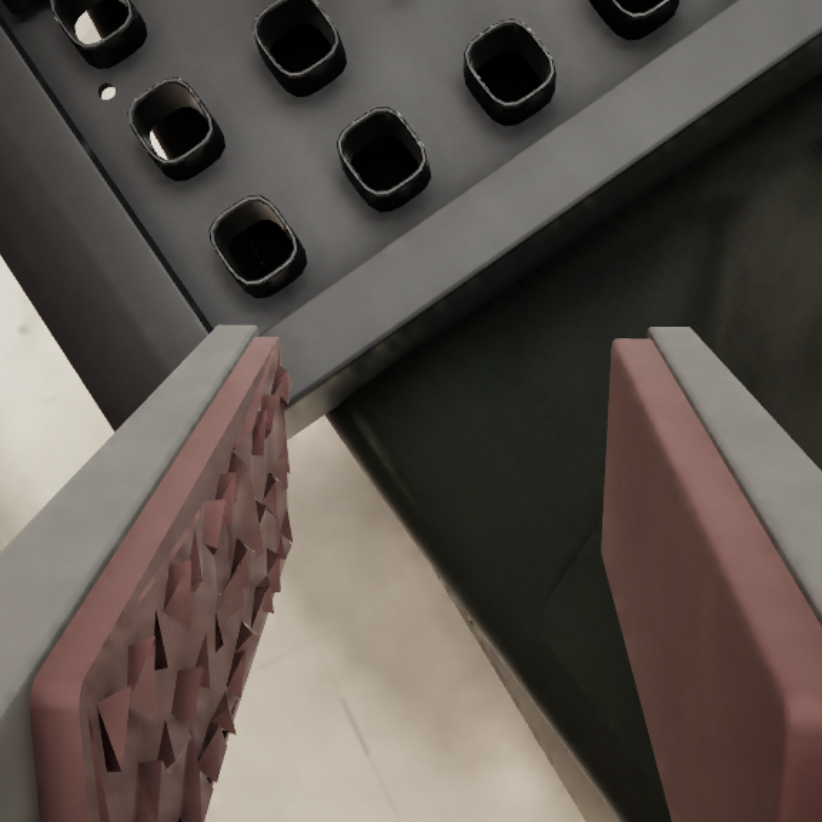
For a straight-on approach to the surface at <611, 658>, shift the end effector 0.021 m right and 0.043 m down.
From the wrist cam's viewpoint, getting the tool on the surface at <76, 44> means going up.
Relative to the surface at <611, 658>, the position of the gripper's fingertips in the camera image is higher.
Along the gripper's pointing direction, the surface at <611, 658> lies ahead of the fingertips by 0.041 m.
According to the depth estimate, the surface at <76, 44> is 0.151 m from the camera.
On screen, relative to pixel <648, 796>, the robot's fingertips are higher.
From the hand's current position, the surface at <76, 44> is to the left.
